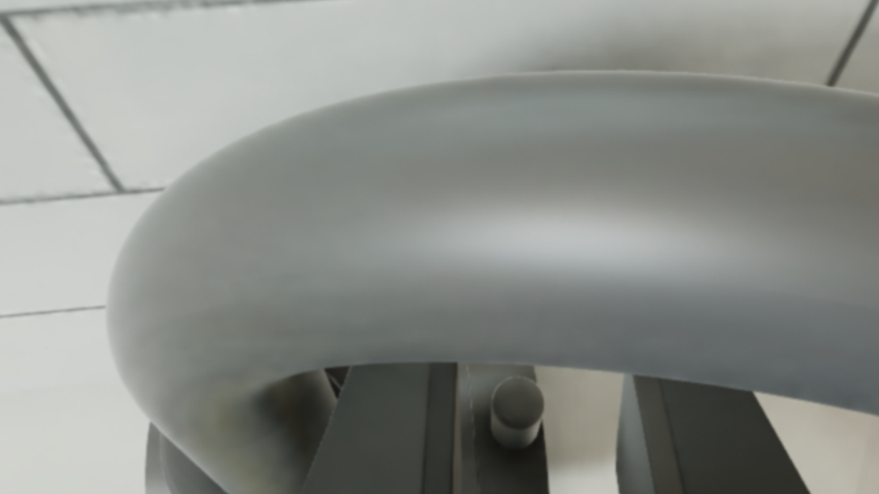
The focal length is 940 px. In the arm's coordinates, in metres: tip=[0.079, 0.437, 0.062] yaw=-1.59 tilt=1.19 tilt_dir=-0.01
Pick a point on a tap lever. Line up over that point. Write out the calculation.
Tap lever: at (497, 429)
Where the gripper would land: (536, 407)
Offset right in the image ≈ -0.005 m
Offset up in the image ≈ 0.000 m
Image right, in the arm's axes = (cos(yaw), sin(yaw)) = (cos(-1.59), sin(-1.59)) = (-0.019, -1.000)
Image up, in the arm's axes = (-sin(yaw), cos(yaw)) = (1.000, -0.019)
Move = offset right × image right + offset up × image up = -0.005 × (-0.019, -1.000) + 0.000 × (1.000, -0.019) = (0.000, 0.005) m
New position = tip + move = (0.079, 0.437) + (0.000, 0.005) = (0.079, 0.442) m
Distance to move = √(0.000² + 0.005²) = 0.005 m
Lined up before the move (within 0.02 m)? 0.005 < 0.02, so yes
